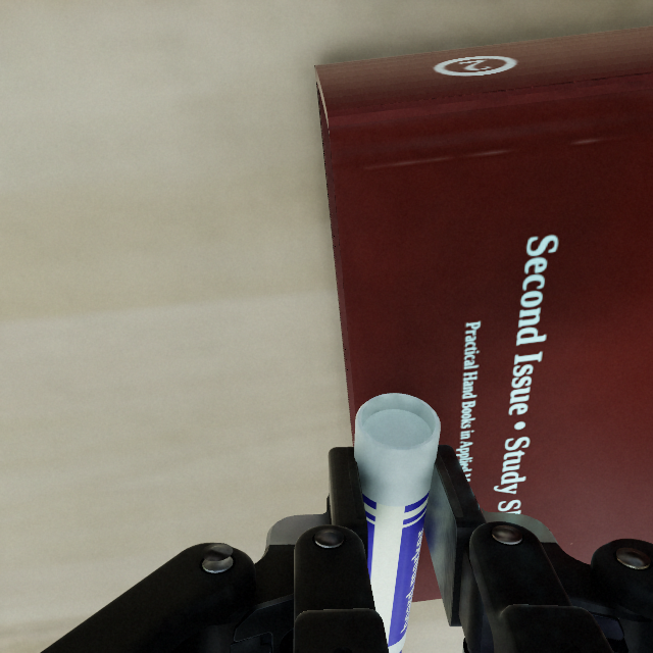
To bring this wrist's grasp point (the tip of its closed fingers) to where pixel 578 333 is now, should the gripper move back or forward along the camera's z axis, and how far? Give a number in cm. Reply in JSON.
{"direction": "forward", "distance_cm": 2.2}

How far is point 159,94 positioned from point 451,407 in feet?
0.399

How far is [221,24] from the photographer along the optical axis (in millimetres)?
157

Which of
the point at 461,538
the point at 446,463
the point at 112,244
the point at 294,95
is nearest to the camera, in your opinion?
the point at 461,538

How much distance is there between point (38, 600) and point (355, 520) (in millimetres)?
240

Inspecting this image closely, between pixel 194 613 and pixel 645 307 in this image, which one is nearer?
pixel 194 613

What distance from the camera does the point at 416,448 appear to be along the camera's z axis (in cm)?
12.7

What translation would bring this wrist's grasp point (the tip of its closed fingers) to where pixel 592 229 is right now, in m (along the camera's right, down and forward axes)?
(0.051, -0.063, 0.003)

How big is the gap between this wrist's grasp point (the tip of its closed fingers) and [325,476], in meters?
0.109

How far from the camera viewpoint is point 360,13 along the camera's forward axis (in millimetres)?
158

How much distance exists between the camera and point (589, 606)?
9.6cm

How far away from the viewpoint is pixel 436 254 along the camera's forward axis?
0.503 ft

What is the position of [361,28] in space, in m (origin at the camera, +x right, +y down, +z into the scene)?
(0.009, -0.078, 0.160)

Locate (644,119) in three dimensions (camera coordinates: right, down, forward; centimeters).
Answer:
(7.2, -4.7, 13.8)

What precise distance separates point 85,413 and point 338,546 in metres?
0.154

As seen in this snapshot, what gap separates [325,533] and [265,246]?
0.110m

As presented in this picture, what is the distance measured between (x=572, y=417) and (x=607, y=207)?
0.235 ft

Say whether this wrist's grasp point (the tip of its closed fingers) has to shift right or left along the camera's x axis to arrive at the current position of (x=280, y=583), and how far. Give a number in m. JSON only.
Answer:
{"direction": "left", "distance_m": 0.023}

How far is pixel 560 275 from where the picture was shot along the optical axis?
0.525 ft

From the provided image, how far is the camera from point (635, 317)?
17.0 centimetres

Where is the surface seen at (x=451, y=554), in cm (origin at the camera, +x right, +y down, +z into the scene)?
(2.4, 4.3, 11.5)

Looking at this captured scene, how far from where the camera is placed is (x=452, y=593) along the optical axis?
0.114 m

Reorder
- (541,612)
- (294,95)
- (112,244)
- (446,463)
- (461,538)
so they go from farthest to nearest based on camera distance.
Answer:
(112,244)
(294,95)
(446,463)
(461,538)
(541,612)

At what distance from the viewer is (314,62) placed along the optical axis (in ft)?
0.537

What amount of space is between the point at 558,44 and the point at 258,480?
7.39 inches

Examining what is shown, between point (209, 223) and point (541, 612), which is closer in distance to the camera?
point (541, 612)

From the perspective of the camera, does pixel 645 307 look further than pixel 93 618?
Yes
